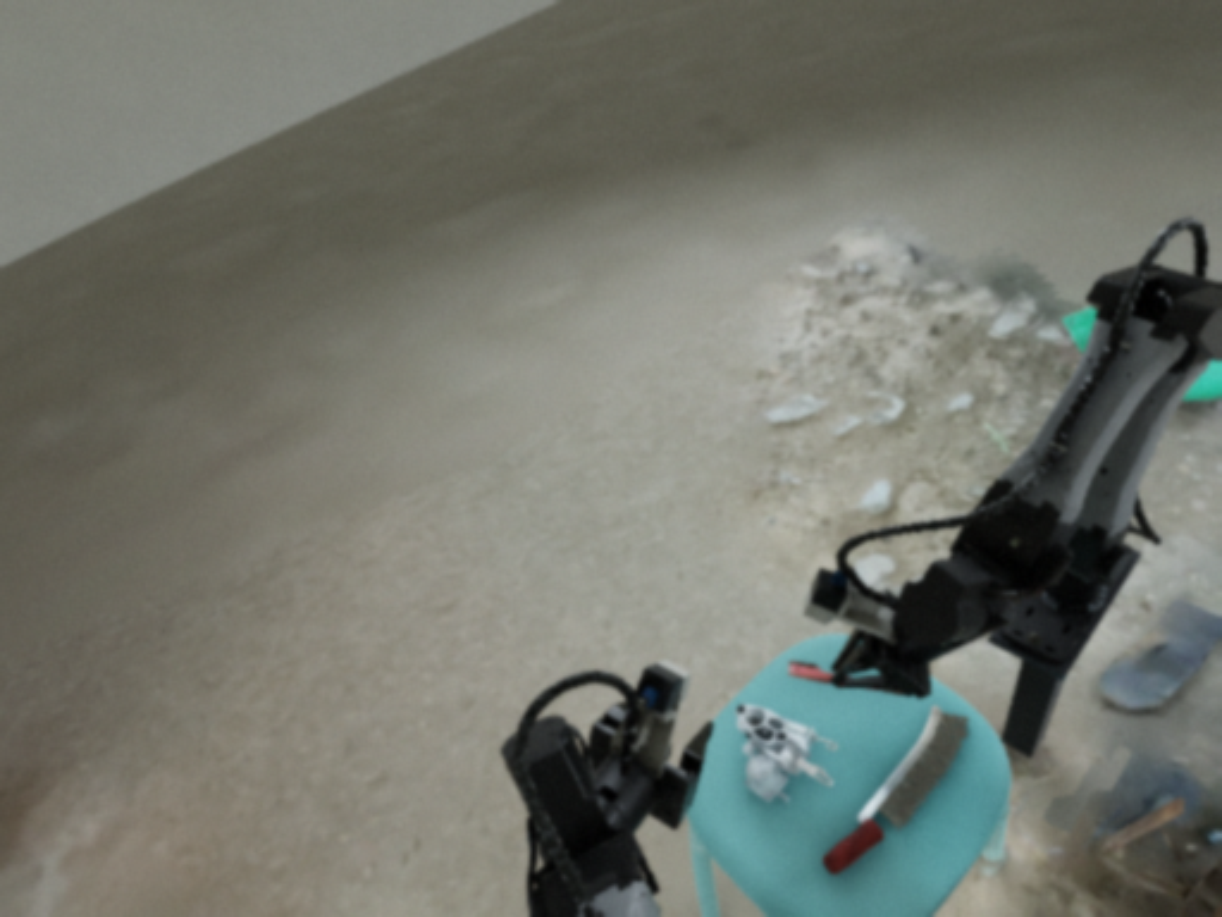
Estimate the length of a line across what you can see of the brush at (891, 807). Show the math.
True size ~ 20.0 cm
Endpoints: (849, 866), (958, 716)
Apparent size = sqrt((958 - 849)**2 + (866 - 716)**2) = 185 px
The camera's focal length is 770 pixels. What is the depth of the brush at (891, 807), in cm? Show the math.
Distance = focal length * true size / apparent size = 770 * 20.0 / 185 = 83.2 cm
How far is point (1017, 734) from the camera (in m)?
1.116
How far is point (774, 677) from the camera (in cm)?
91.5
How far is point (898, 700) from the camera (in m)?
0.860
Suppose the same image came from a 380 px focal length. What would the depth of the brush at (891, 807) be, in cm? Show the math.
Distance = focal length * true size / apparent size = 380 * 20.0 / 185 = 41.1 cm
